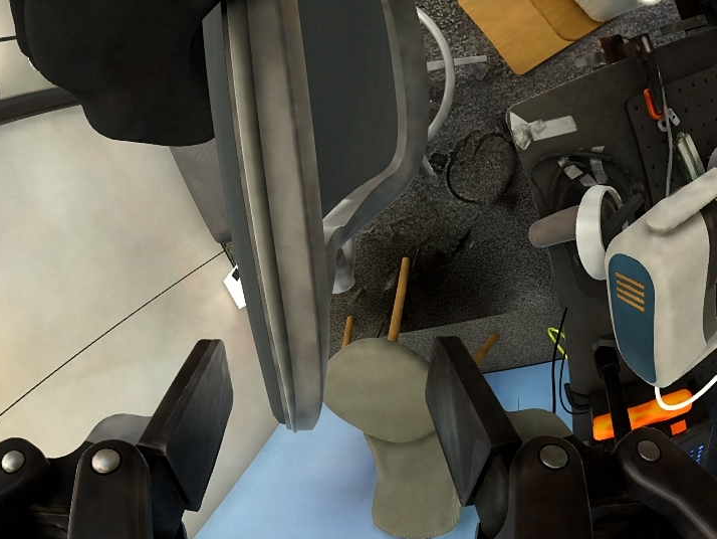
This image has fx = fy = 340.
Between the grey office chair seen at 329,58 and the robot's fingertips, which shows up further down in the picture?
the robot's fingertips
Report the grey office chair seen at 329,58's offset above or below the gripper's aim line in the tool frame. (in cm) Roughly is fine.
11 cm up
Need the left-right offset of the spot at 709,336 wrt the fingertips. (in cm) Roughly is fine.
35 cm to the right
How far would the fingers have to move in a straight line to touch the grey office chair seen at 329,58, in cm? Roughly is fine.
18 cm
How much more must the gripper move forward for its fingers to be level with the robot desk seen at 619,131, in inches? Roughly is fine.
10 in
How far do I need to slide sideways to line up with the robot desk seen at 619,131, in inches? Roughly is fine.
14 in to the right
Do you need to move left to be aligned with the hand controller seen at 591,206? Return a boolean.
false
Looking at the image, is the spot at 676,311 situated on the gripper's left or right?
right
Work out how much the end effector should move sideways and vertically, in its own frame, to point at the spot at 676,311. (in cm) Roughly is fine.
26 cm to the right, then 4 cm down
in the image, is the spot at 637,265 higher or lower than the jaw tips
higher
